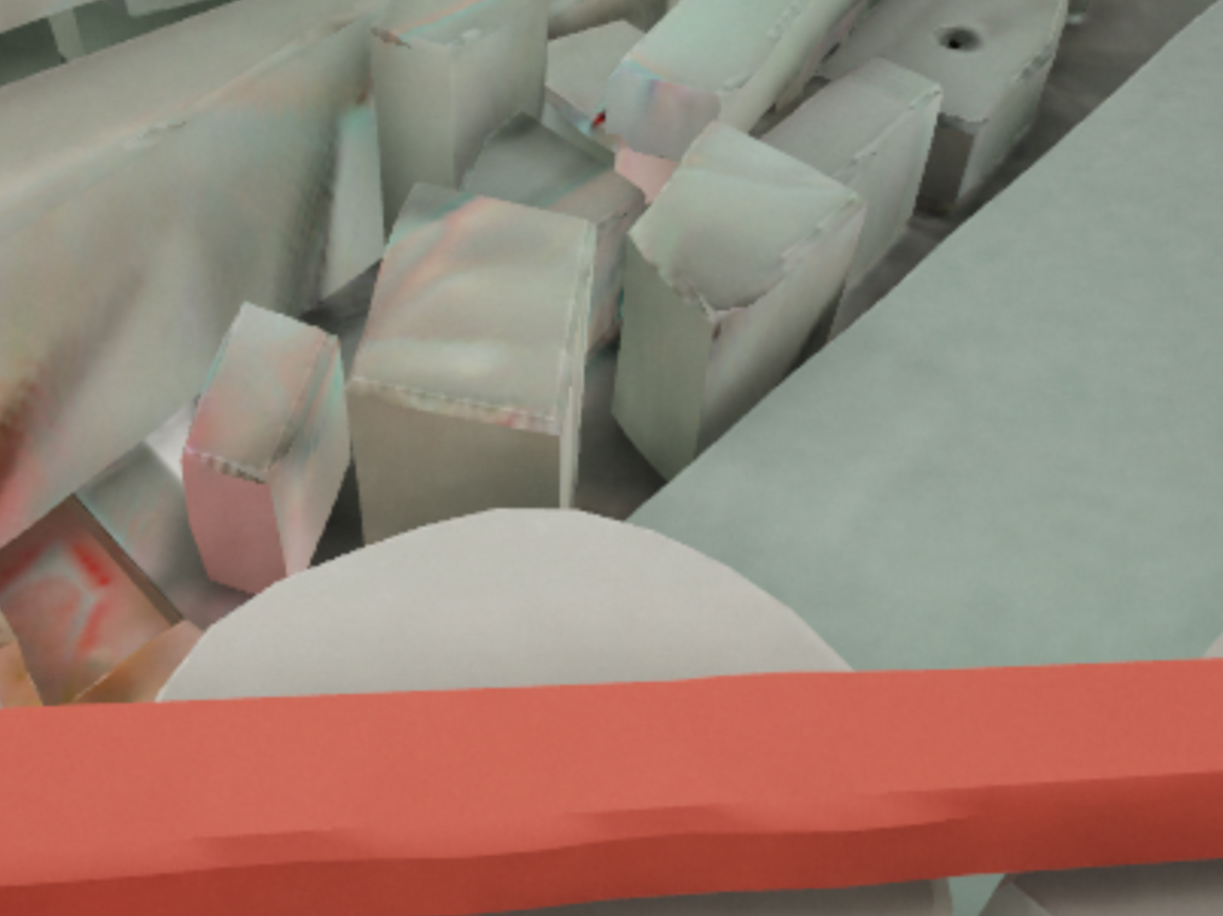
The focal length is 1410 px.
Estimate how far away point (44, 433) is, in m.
0.19
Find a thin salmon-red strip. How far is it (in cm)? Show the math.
Pixel: (278, 820)
Edges: (454, 691), (463, 915)
Apparent size = sqrt((463 - 454)**2 + (915 - 691)**2) = 224 px
Real size ~ 1.9 cm
Depth = focal length * real size / apparent size = 1410 * 1.9 / 224 = 12.0 cm
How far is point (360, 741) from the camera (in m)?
0.12
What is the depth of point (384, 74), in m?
0.21
